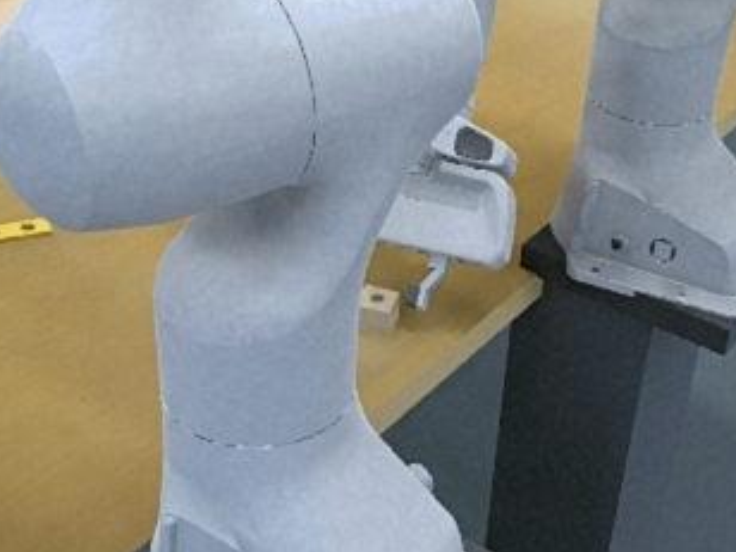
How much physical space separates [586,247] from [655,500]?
0.369 meters

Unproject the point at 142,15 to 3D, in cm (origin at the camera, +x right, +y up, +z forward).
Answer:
(-9.5, 11.0, 56.4)

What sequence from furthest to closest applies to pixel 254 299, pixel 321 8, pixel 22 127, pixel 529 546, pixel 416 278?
pixel 529 546 > pixel 416 278 > pixel 254 299 > pixel 321 8 > pixel 22 127

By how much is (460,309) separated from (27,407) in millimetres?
354

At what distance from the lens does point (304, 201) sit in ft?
2.174

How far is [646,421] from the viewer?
47.16 inches

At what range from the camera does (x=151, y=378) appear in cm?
100.5

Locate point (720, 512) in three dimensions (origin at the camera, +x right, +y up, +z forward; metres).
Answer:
(0.632, -0.425, 2.256)

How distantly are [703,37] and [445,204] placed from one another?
243 millimetres

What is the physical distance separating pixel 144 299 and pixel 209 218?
0.398m

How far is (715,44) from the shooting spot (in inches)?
39.88

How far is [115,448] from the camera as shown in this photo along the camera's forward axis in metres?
0.939

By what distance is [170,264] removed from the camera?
69.6 cm

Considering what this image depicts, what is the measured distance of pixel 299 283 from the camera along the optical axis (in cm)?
66.6

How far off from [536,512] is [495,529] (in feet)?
0.222

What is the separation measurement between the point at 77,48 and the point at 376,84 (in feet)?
0.458

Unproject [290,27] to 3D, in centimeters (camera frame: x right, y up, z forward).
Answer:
(-3.4, 11.2, 59.5)

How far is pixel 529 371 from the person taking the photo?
1.219 metres

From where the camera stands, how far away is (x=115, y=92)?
21.86 inches

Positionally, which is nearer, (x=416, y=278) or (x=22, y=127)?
(x=22, y=127)

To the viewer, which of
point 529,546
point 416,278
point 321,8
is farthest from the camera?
point 529,546

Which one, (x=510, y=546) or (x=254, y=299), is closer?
(x=254, y=299)

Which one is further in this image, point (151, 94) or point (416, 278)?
point (416, 278)
